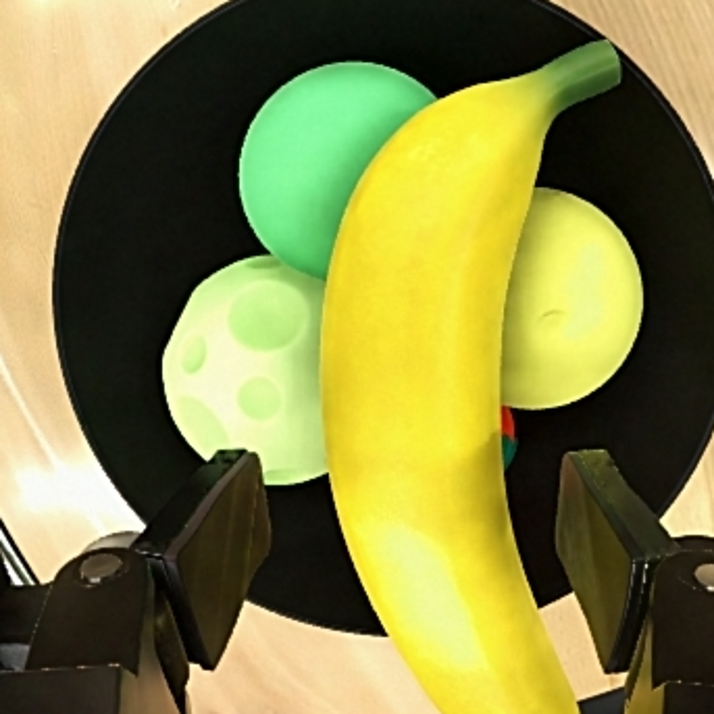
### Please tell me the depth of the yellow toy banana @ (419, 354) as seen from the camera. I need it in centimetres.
9.1 cm

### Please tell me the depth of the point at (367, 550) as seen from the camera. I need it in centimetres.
10.2 cm

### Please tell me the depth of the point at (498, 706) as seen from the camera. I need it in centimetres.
9.8 cm

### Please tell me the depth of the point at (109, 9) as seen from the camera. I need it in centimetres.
16.8 cm

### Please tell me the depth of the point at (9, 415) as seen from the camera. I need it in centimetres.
22.1 cm

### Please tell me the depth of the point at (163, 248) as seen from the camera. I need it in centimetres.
15.9 cm

